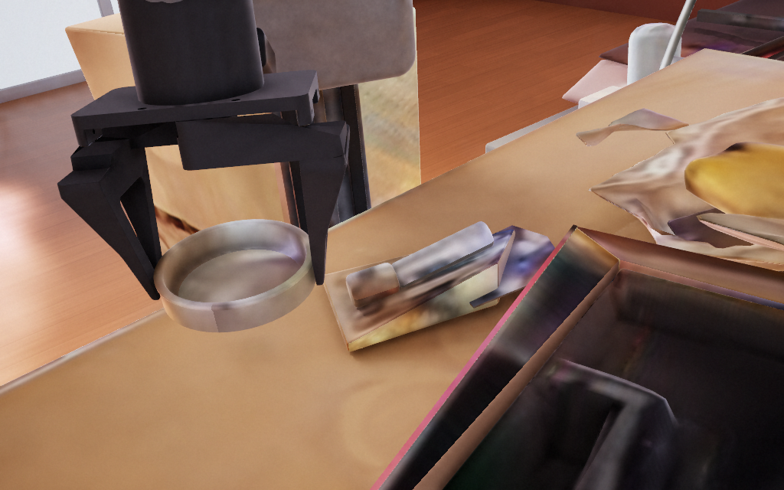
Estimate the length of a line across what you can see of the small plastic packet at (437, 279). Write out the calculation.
Real span ≈ 18.0 cm
Edge pixels: (335, 315), (550, 241)
Apparent span = sqrt((550 - 335)^2 + (315 - 241)^2) = 227 px
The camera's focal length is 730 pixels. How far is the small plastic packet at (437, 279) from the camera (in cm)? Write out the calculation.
Depth = focal length * real span / apparent span = 730 * 18.0 / 227 = 57.9 cm
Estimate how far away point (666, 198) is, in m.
0.62
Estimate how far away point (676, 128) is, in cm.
50.1
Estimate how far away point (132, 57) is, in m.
0.31
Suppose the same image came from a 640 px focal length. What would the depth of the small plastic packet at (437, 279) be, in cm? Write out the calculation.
Depth = focal length * real span / apparent span = 640 * 18.0 / 227 = 50.7 cm
